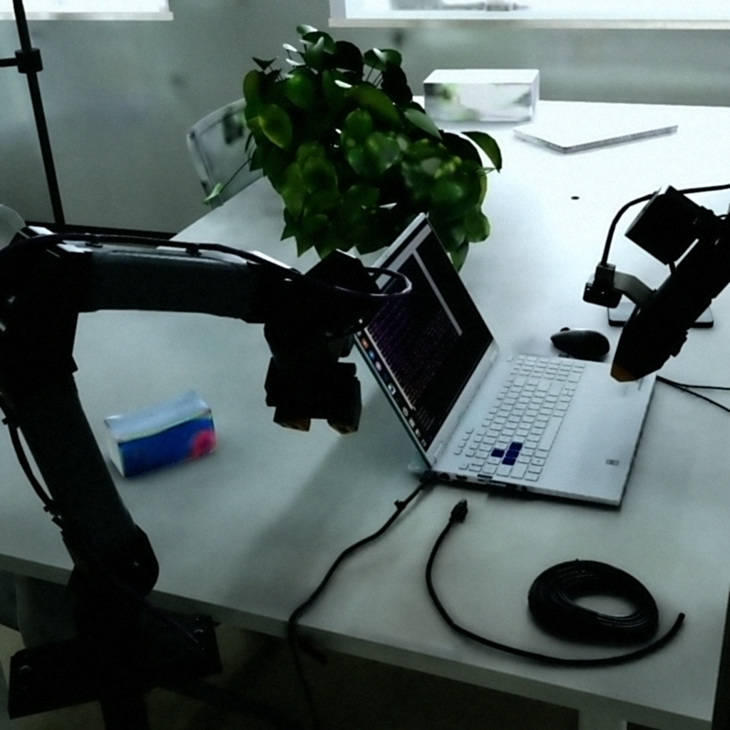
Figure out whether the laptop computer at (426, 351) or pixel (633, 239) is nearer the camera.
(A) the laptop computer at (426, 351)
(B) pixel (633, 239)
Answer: (B) pixel (633, 239)
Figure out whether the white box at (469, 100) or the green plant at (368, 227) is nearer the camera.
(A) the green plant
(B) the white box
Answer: (A) the green plant
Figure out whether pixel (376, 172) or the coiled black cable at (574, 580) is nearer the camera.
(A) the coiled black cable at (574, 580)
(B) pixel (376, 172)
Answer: (A) the coiled black cable at (574, 580)
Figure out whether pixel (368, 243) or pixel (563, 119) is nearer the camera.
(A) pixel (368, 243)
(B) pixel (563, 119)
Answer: (A) pixel (368, 243)
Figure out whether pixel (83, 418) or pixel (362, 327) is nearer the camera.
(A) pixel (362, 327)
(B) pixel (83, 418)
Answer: (B) pixel (83, 418)
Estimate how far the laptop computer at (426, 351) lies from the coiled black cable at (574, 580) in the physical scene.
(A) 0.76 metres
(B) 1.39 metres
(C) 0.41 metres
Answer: (C) 0.41 metres
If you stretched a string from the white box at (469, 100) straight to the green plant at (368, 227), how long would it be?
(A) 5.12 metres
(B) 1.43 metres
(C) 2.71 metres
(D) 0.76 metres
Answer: (B) 1.43 metres
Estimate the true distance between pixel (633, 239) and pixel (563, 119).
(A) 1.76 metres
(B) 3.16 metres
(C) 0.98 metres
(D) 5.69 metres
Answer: (A) 1.76 metres
